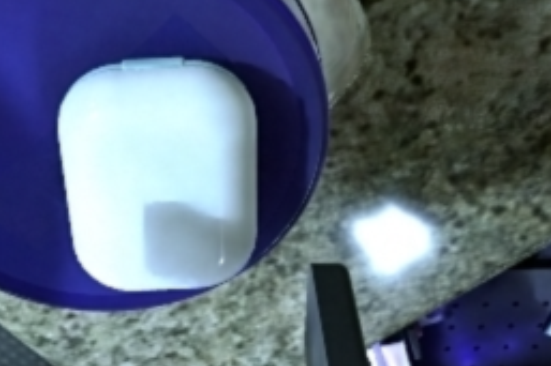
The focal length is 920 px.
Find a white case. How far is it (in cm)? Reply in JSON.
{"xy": [125, 176], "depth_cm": 20.3}
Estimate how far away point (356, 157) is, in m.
0.44
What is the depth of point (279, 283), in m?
0.48
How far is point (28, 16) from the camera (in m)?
0.21
